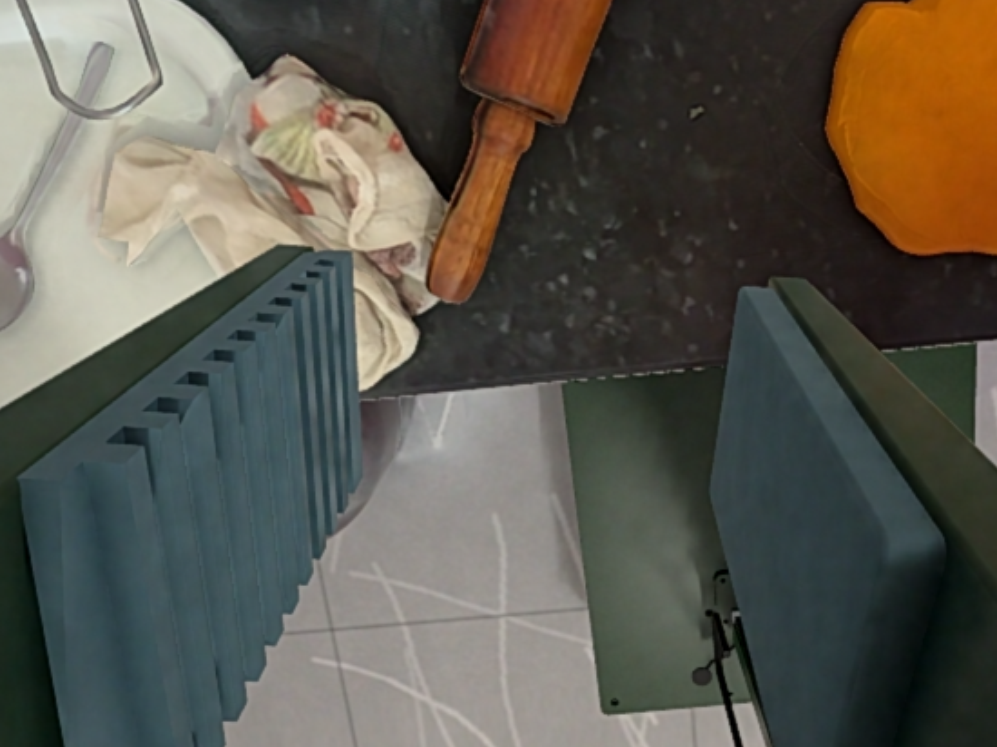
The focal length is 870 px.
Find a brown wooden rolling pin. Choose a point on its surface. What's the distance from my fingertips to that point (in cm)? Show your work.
Where the fingertips would meet: at (536, 381), depth ≈ 8.7 cm
Brown wooden rolling pin: at (532, 17), depth ≈ 37.1 cm
Ahead = object depth - fingertip depth = 37.1 - 8.7 = 28.4 cm
Right of the fingertips ≈ -1.4 cm
Down from the fingertips ≈ -17.3 cm
Total distance = √(ahead² + right² + down²) = √(28.4² + (-1.4)² + (-17.3)²) = 33.3 cm
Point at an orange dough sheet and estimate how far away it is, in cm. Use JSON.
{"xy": [923, 113], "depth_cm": 42.2}
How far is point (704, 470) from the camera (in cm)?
111.0
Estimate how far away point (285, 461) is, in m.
0.066
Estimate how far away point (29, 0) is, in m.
0.401
